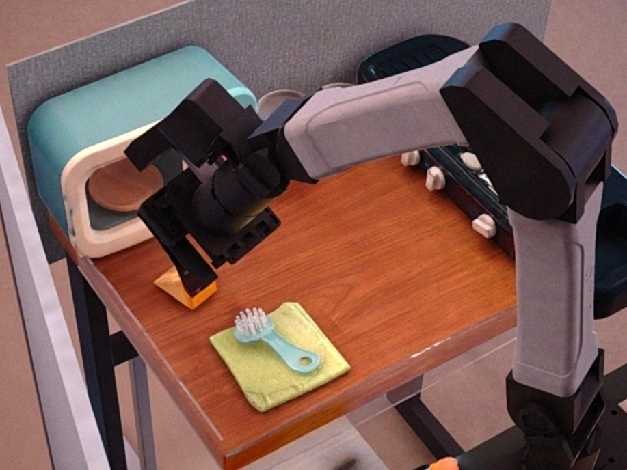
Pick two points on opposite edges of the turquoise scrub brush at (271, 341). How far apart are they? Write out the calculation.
Actual size ≈ 8.7 cm
Opposite edges: (242, 318), (308, 372)
Size in the image = √((308 − 242)² + (372 − 318)²) = 85 px
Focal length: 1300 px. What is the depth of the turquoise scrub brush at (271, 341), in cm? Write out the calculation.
Distance from the camera = focal length × actual size ÷ size in the image = 1300 × 8.7 ÷ 85 = 133.1 cm
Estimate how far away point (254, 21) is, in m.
1.460
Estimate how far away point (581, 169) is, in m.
0.928
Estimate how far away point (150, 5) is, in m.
2.920
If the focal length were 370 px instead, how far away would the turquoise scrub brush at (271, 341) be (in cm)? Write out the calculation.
Distance from the camera = focal length × actual size ÷ size in the image = 370 × 8.7 ÷ 85 = 37.9 cm
